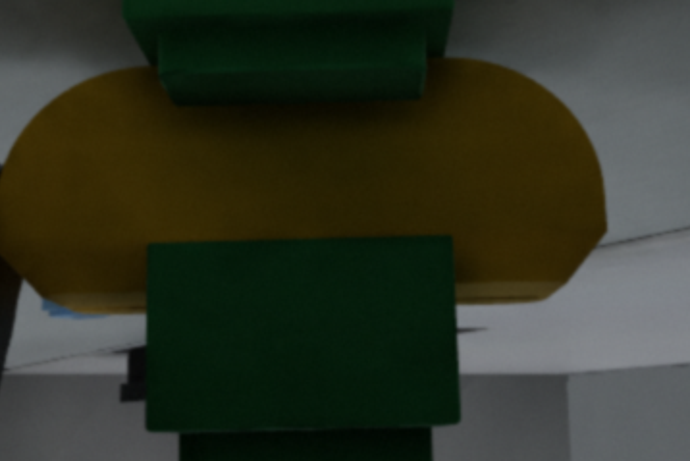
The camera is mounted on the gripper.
> How far must the fingertips go to be at pixel (108, 14)?
(A) 0.03 metres
(B) 0.06 metres
(C) 0.09 metres
A
